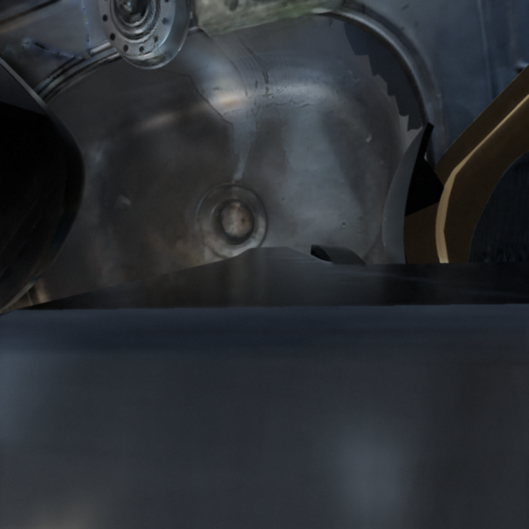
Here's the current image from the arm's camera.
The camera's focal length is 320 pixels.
* **the sink bowl at pixel column 381, row 51 side relative to gripper (left/right):** right
* **the sink bowl at pixel column 381, row 51 forward distance from tips along the gripper's axis (metres):** 0.198
